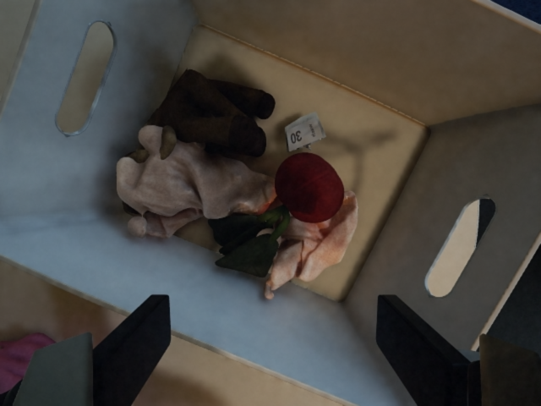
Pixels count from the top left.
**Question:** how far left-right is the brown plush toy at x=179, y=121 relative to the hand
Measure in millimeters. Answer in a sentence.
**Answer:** Laterally, the brown plush toy at x=179, y=121 lies away from the gripper tips by 96 millimeters to the left.

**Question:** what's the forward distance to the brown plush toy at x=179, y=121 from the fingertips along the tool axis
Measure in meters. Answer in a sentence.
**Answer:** Along where the gripper points, the separation between its tips and the brown plush toy at x=179, y=121 is 0.140 meters.

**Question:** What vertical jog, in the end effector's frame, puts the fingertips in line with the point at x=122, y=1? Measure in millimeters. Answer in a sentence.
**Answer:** For the arm to point straight at the point at x=122, y=1, its up/down shift in the gripper frame is 213 millimeters up.

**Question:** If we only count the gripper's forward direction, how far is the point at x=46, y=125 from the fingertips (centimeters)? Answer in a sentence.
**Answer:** For the fingertips to be even with the point at x=46, y=125, the arm must advance 8.4 centimeters.

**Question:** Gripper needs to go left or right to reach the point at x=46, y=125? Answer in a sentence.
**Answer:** From the hand's current position, the point at x=46, y=125 is to the left.

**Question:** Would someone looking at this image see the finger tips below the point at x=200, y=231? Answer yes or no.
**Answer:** Yes.

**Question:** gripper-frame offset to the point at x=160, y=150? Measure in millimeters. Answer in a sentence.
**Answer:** The hand-frame displacement from the fingertips to the point at x=160, y=150 is 114 millimeters to the left, 89 millimeters up and 134 millimeters forward.

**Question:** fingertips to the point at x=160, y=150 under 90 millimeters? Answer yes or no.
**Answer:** No.

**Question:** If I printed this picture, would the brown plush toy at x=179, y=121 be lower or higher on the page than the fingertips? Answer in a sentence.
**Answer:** In the picture, the brown plush toy at x=179, y=121 appears higher than the fingertips.

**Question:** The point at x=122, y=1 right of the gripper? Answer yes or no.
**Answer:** No.

